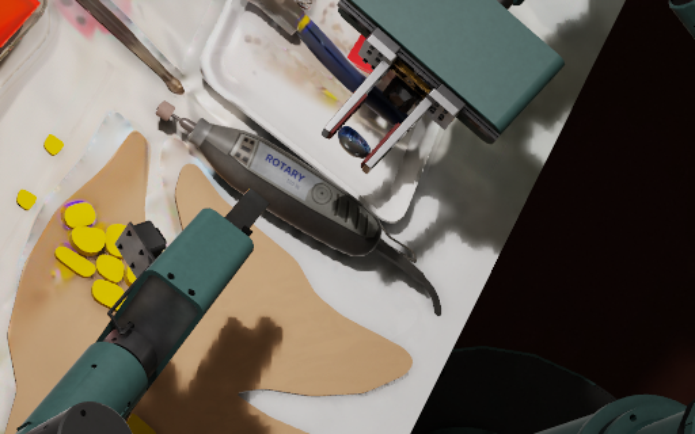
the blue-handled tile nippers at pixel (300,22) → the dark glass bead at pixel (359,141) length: 20 centimetres
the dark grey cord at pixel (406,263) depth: 157 centimetres
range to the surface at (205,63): 156 centimetres
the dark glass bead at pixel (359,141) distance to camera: 142 centimetres
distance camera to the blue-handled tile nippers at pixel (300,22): 159 centimetres
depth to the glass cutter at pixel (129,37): 156 centimetres
